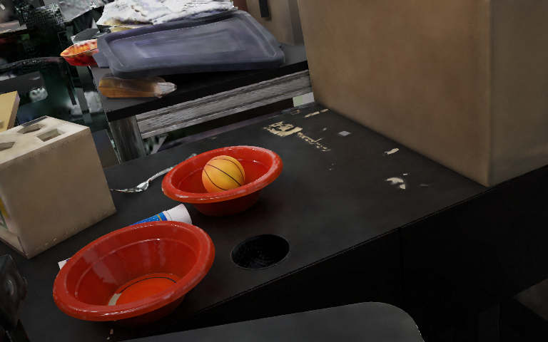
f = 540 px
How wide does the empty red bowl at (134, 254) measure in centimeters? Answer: 16.9
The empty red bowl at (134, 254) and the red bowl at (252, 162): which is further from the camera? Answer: red bowl
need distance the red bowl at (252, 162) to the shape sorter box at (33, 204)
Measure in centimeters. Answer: 31.4
